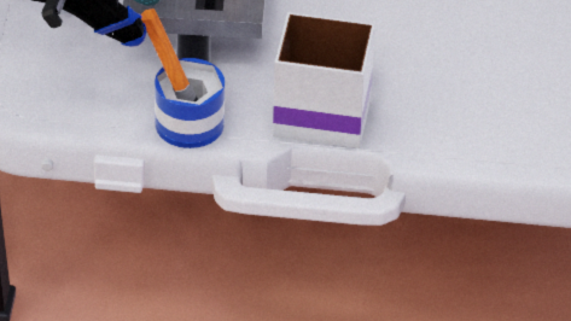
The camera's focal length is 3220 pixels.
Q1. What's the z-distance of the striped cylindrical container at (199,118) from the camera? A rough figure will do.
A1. From the viewpoint of this photo, the striped cylindrical container at (199,118) is 2.4 m away.

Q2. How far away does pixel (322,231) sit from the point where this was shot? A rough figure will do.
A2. The depth of pixel (322,231) is 2.6 m.

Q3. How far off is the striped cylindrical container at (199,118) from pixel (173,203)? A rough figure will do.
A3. The straight-line distance between pixel (173,203) and the striped cylindrical container at (199,118) is 0.3 m.

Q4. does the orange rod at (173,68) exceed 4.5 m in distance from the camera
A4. no

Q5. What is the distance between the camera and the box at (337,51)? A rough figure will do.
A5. The box at (337,51) sits 2.4 m from the camera.

